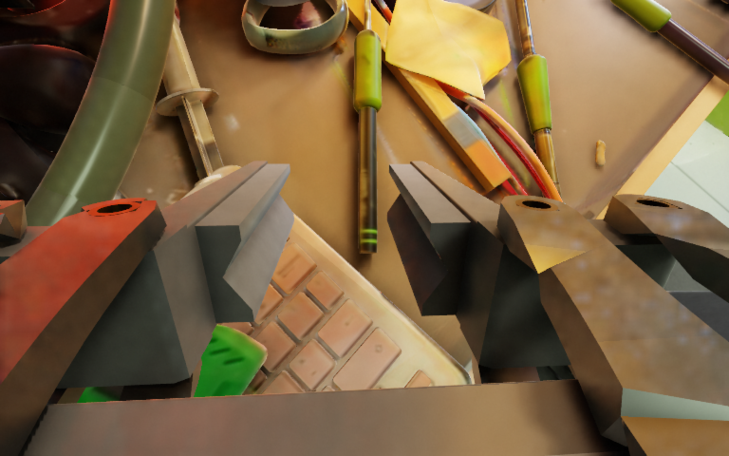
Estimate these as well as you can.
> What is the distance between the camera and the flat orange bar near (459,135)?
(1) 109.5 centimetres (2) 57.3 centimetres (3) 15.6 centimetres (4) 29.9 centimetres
3
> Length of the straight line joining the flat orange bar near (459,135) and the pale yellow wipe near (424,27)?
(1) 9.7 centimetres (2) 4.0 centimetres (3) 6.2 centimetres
3
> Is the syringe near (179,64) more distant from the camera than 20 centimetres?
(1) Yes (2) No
2
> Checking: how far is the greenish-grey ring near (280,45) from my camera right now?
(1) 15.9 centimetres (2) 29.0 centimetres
1
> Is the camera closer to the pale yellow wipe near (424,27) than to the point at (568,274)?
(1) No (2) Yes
1
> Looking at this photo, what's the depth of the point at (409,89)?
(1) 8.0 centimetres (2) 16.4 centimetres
2
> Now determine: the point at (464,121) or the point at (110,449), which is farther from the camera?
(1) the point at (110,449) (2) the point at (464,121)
2
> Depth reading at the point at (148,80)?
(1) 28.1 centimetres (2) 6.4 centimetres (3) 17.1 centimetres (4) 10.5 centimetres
4
